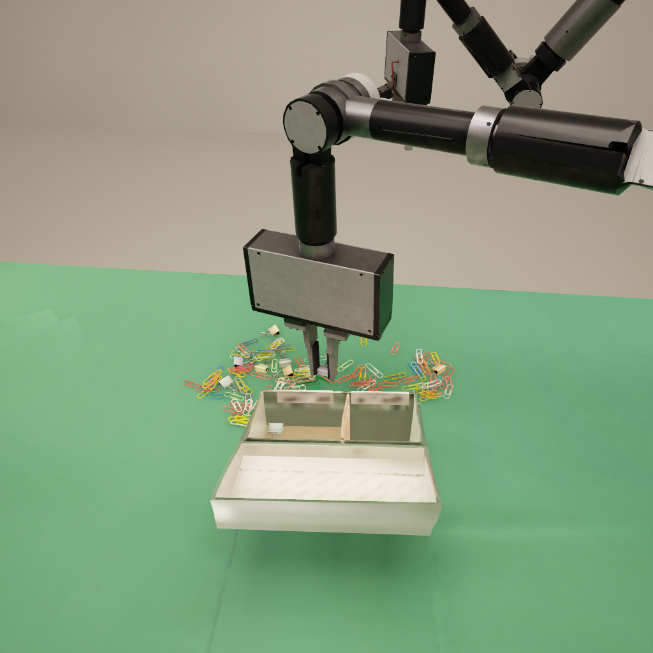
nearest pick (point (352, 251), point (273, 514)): point (273, 514)
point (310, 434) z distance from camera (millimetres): 688
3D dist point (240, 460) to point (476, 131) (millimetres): 354
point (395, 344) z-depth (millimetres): 855
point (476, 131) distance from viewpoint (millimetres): 482
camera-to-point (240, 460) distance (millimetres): 573
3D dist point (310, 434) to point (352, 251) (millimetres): 211
